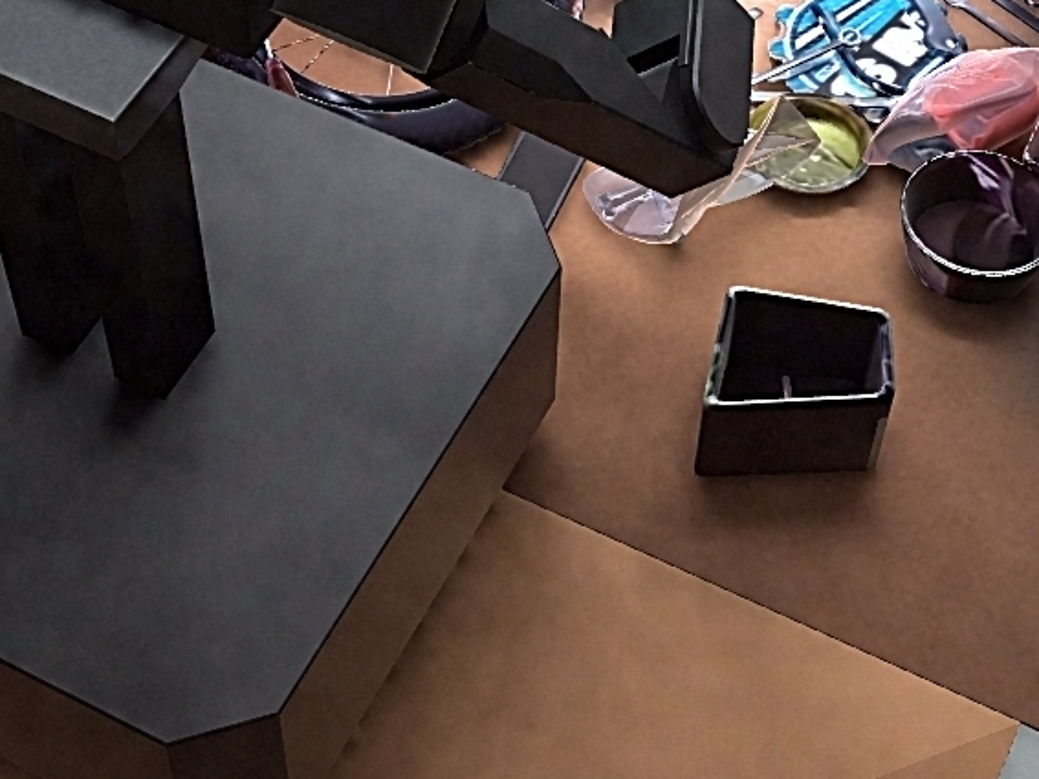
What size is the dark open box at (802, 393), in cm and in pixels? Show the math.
Physical size ≈ 16.8 cm
Edges: (707, 378), (890, 408)
Size in pixels = √((890 − 707)² + (408 − 378)²) = 185 px
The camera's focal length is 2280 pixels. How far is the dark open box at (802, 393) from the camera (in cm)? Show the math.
Distance from the camera = focal length × physical size / size in pixels = 2280 × 16.8 / 185 = 207.0 cm
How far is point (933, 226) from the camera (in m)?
2.343
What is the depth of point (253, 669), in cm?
175.5
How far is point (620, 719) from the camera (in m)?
2.007
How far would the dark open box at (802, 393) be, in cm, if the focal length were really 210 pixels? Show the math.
Distance from the camera = focal length × physical size / size in pixels = 210 × 16.8 / 185 = 19.1 cm
